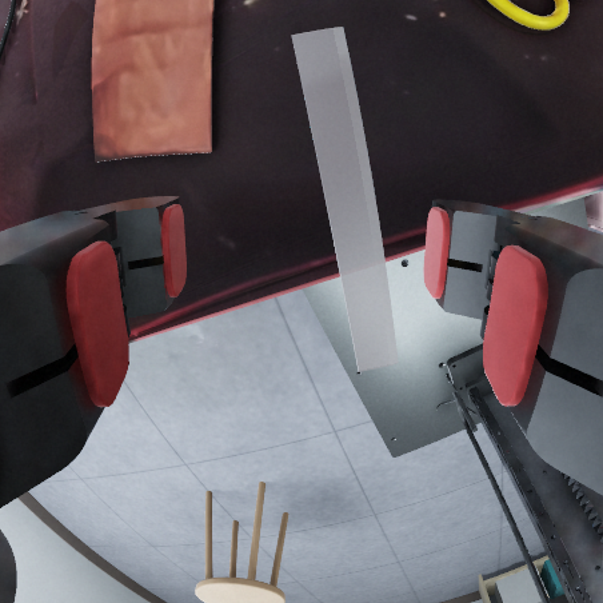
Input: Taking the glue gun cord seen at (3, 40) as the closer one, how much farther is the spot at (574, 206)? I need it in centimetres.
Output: 37.9 cm.
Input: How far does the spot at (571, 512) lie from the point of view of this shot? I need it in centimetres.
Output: 37.9 cm.
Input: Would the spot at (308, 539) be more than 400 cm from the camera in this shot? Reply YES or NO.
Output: NO.
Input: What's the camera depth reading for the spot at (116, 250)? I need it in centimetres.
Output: 11.6 cm.
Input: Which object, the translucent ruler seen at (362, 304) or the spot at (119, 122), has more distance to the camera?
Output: The translucent ruler seen at (362, 304).
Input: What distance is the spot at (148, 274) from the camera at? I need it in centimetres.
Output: 13.0 cm.
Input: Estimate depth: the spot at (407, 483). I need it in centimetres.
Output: 144.3 cm.
